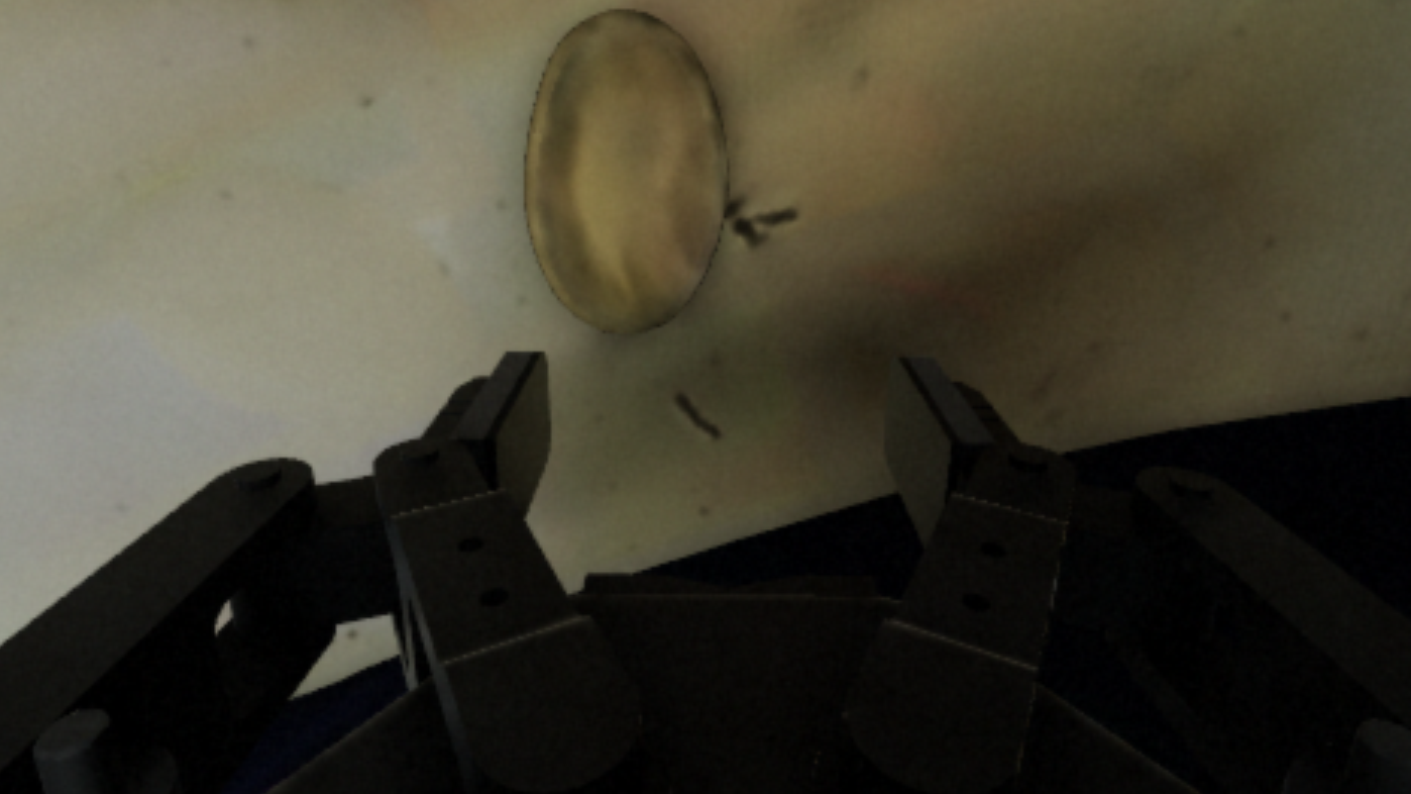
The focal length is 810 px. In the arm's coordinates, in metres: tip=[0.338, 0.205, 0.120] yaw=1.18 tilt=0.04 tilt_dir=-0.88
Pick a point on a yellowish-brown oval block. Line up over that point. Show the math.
Yellowish-brown oval block: at (604, 134)
Where the gripper would land: (719, 303)
Offset right in the picture ≈ -0.027 m
Offset up in the picture ≈ 0.042 m
Picture right, in the arm's axes = (cos(yaw), sin(yaw)) = (cos(1.18), sin(1.18)) = (0.381, 0.925)
Picture up, in the arm's axes = (-sin(yaw), cos(yaw)) = (-0.925, 0.381)
Move = offset right × picture right + offset up × picture up = -0.027 × (0.381, 0.925) + 0.042 × (-0.925, 0.381) = (-0.049, -0.009) m
Goal = tip + move = (0.338, 0.205) + (-0.049, -0.009) = (0.289, 0.196) m
Length of the move = √((-0.049)² + (-0.009)²) = 0.050 m
Lined up to begin with (within 0.02 m)? 0.050 ≥ 0.02, so no
